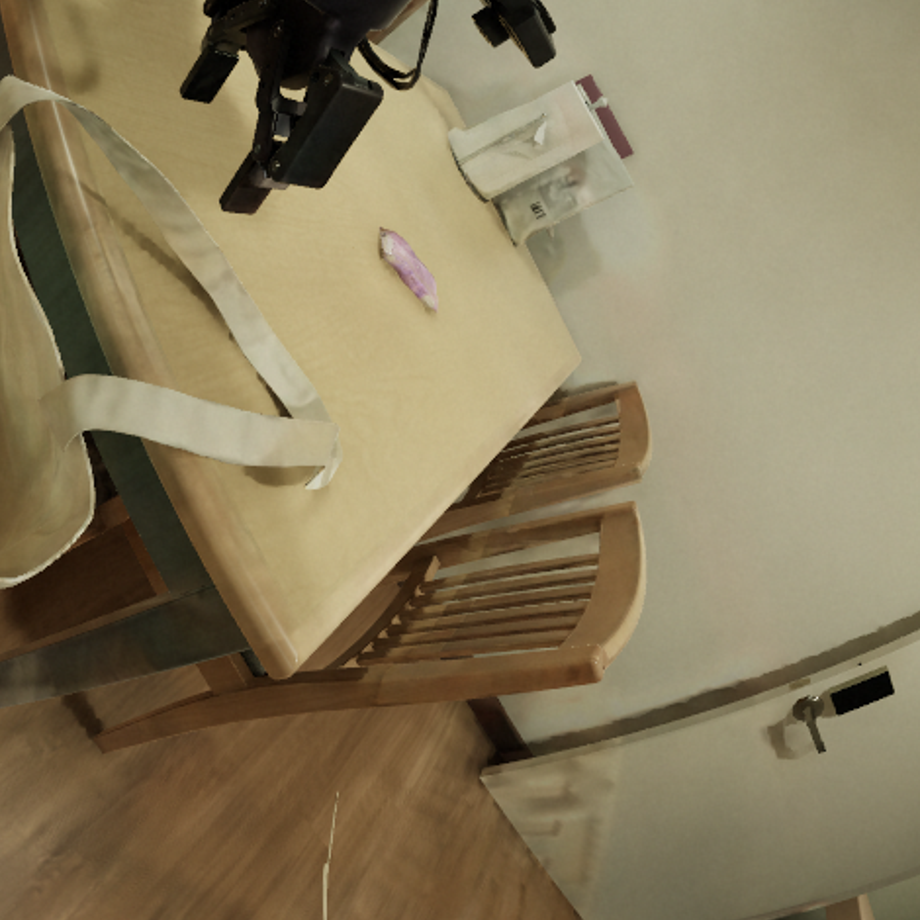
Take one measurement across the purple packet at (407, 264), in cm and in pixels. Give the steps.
Actual span ≈ 11.8 cm
Opposite edges: (379, 231), (438, 302)
Apparent span = √((438 − 379)² + (302 − 231)²) = 92 px
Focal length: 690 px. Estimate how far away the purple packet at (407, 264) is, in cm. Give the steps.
Depth = focal length × actual span / apparent span = 690 × 11.8 / 92 = 88.5 cm
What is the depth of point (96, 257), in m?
0.390
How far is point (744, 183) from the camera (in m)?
1.501
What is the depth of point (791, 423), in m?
1.572
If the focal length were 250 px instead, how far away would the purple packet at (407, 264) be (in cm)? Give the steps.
Depth = focal length × actual span / apparent span = 250 × 11.8 / 92 = 32.1 cm
